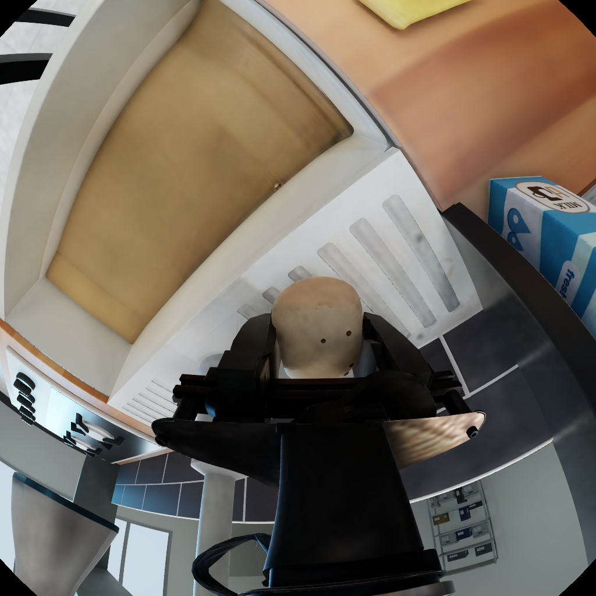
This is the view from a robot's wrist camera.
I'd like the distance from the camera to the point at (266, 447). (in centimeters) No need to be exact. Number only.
7

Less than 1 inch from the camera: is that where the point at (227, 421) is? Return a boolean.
false

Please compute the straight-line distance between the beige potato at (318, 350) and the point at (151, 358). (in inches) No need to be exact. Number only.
6

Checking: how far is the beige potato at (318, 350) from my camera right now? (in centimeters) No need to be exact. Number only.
10

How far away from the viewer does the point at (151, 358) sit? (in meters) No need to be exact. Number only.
0.18

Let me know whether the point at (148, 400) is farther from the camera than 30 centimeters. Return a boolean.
false

